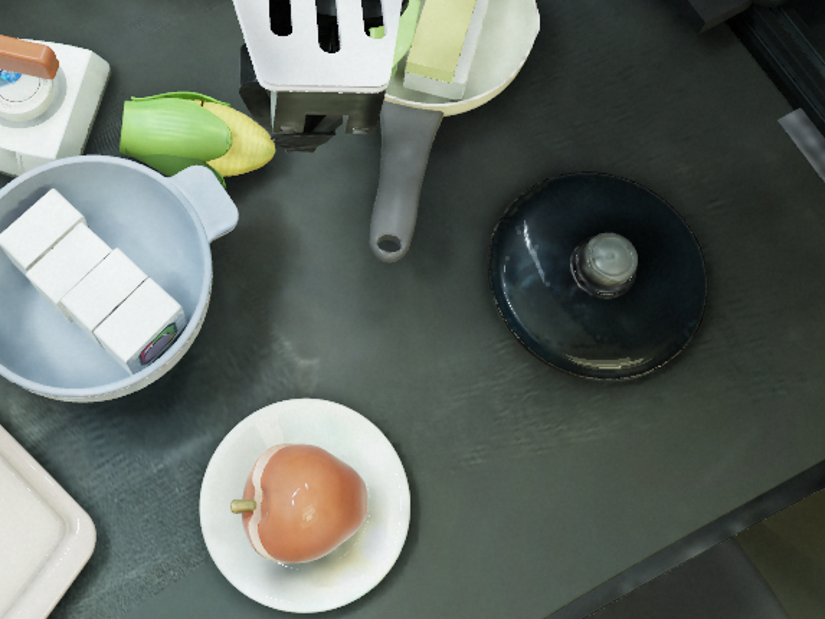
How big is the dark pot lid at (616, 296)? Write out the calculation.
Physical span ≈ 11.4 cm
Endpoints: (517, 197), (676, 356)
Span in the image = sqrt((676 - 517)^2 + (356 - 197)^2) = 225 px
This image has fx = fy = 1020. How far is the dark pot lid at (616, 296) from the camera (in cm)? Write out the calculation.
Depth = focal length * physical span / span in the image = 1020 * 11.4 / 225 = 51.7 cm
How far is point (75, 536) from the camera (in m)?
0.478
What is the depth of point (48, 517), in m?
0.491
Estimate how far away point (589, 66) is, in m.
0.581
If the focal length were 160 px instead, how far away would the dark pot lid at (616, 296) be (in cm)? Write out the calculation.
Depth = focal length * physical span / span in the image = 160 * 11.4 / 225 = 8.1 cm
